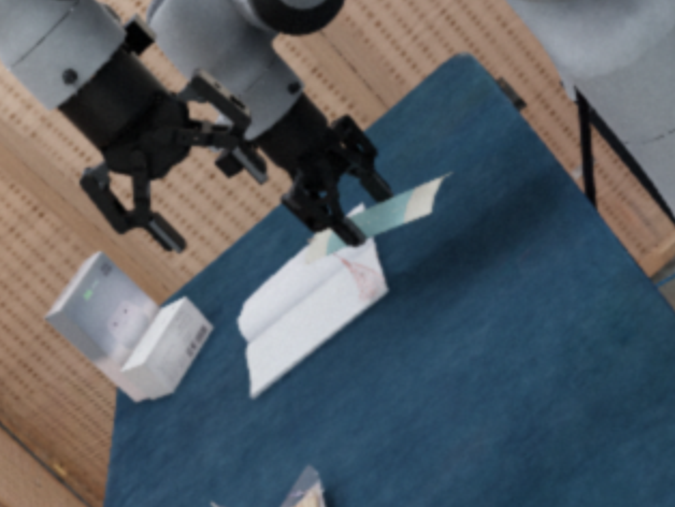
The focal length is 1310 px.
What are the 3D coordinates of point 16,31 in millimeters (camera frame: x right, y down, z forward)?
(-244, -169, 993)

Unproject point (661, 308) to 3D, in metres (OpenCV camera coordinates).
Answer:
(0.269, 0.048, 1.145)

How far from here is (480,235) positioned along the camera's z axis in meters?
1.495

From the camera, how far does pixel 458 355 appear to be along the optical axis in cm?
132.2

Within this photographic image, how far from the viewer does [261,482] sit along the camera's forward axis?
55.59 inches

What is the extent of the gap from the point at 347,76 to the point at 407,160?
0.602m

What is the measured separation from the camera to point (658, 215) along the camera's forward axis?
8.574 ft

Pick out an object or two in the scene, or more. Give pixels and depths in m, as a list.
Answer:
- tall white box (99, 334): 1.814 m
- green cream strip (422, 205): 1.400 m
- white small box (164, 346): 1.809 m

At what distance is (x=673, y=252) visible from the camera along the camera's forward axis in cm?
263.2

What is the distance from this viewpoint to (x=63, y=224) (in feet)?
7.920

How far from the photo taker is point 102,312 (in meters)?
1.825

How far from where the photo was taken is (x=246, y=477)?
4.741 ft
